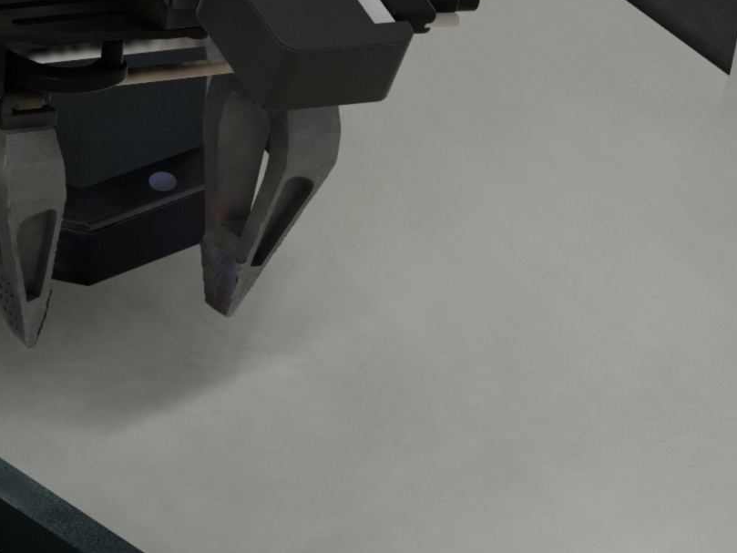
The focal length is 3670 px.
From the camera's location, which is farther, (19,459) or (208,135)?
(19,459)

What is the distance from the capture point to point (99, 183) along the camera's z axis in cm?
138.6

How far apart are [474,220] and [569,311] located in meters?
0.064

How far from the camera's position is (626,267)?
5.063 feet

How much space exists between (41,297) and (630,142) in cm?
50.3

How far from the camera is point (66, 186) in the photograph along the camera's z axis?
1.383 metres

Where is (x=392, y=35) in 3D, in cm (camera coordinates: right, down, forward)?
(0.7, -7.0, 106.5)

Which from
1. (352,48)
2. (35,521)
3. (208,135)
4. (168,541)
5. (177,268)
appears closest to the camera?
(352,48)

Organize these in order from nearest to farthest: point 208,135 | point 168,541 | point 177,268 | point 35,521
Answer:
point 208,135, point 35,521, point 168,541, point 177,268

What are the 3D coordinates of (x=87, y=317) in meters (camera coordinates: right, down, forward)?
(-0.114, 0.017, 1.493)

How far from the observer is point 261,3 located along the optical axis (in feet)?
3.464

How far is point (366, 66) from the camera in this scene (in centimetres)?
106.6

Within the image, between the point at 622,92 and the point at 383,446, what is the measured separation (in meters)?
0.248

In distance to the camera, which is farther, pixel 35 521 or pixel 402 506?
pixel 402 506

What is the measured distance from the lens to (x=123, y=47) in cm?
111.8

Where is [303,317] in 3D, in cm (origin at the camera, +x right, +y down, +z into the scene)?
(-2.6, 1.7, 150.5)

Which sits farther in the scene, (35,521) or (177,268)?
(177,268)

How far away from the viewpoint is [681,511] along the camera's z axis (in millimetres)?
1446

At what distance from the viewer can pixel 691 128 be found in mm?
1611

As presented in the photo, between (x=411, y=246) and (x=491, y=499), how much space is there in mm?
144

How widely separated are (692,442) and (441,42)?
0.840 feet

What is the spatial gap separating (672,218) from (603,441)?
0.455 ft

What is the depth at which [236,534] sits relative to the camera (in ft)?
4.646
